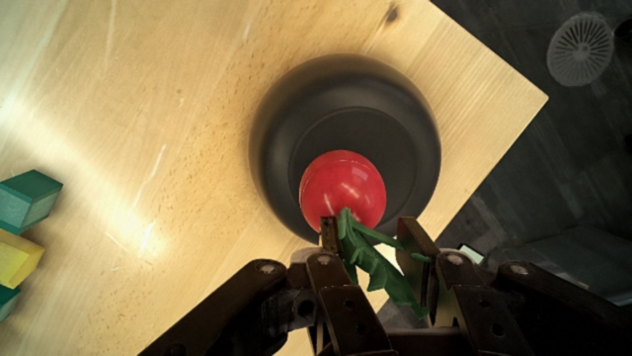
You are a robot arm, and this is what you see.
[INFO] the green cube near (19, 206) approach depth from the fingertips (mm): 119
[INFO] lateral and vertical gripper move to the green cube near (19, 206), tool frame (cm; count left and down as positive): (+25, +3)
